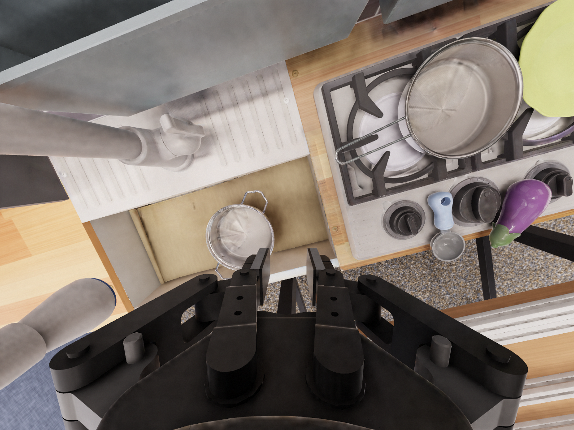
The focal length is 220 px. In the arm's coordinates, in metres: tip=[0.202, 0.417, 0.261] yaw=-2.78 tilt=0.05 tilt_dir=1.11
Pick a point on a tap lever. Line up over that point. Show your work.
Tap lever: at (173, 132)
Going straight down, the gripper lands at: (293, 204)
Gap right in the picture ≈ -0.096 m
Gap up in the picture ≈ 0.092 m
Picture right, in the arm's axes = (cos(yaw), sin(yaw)) = (cos(-2.78), sin(-2.78)) = (-0.935, -0.354)
Picture up, in the arm's axes = (-sin(yaw), cos(yaw)) = (0.354, -0.935)
Move = gap right * picture right + gap up * picture up = -0.096 * (-0.935, -0.354) + 0.092 * (0.354, -0.935) = (0.122, -0.052) m
New position = tip + move = (0.202, 0.417) + (0.122, -0.052) = (0.324, 0.365) m
Length of the move = sqrt(0.122^2 + (-0.052)^2) = 0.133 m
Lined up to begin with (within 0.02 m)? 0.133 >= 0.02, so no
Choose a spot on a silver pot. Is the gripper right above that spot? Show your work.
Silver pot: at (245, 230)
Going straight down, the gripper lands at: (293, 204)
Gap right in the picture ≈ -0.074 m
Gap up in the picture ≈ -0.035 m
Picture right, in the arm's axes = (cos(yaw), sin(yaw)) = (cos(-2.78), sin(-2.78)) = (-0.935, -0.354)
Picture up, in the arm's axes = (-sin(yaw), cos(yaw)) = (0.354, -0.935)
Move = gap right * picture right + gap up * picture up = -0.074 * (-0.935, -0.354) + (-0.035) * (0.354, -0.935) = (0.057, 0.059) m
New position = tip + move = (0.202, 0.417) + (0.057, 0.059) = (0.259, 0.476) m
Length of the move = sqrt(0.057^2 + 0.059^2) = 0.082 m
Lined up (within 0.02 m)? 0.082 >= 0.02, so no
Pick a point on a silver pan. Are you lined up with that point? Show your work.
Silver pan: at (486, 82)
Going straight down, the gripper lands at: (293, 204)
Gap right in the picture ≈ 0.186 m
Gap up in the picture ≈ 0.142 m
Picture right, in the arm's axes = (cos(yaw), sin(yaw)) = (cos(-2.78), sin(-2.78)) = (-0.935, -0.354)
Picture up, in the arm's axes = (-sin(yaw), cos(yaw)) = (0.354, -0.935)
Move = gap right * picture right + gap up * picture up = 0.186 * (-0.935, -0.354) + 0.142 * (0.354, -0.935) = (-0.124, -0.199) m
New position = tip + move = (0.202, 0.417) + (-0.124, -0.199) = (0.078, 0.218) m
Length of the move = sqrt((-0.124)^2 + (-0.199)^2) = 0.234 m
Lined up (within 0.02 m)? 0.234 >= 0.02, so no
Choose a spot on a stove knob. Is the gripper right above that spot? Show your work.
Stove knob: at (402, 220)
Going straight down, the gripper lands at: (293, 204)
Gap right in the picture ≈ 0.126 m
Gap up in the picture ≈ 0.004 m
Picture right, in the arm's axes = (cos(yaw), sin(yaw)) = (cos(-2.78), sin(-2.78)) = (-0.935, -0.354)
Picture up, in the arm's axes = (-sin(yaw), cos(yaw)) = (0.354, -0.935)
Move = gap right * picture right + gap up * picture up = 0.126 * (-0.935, -0.354) + 0.004 * (0.354, -0.935) = (-0.116, -0.048) m
New position = tip + move = (0.202, 0.417) + (-0.116, -0.048) = (0.086, 0.369) m
Length of the move = sqrt((-0.116)^2 + (-0.048)^2) = 0.126 m
Lined up (within 0.02 m)? 0.126 >= 0.02, so no
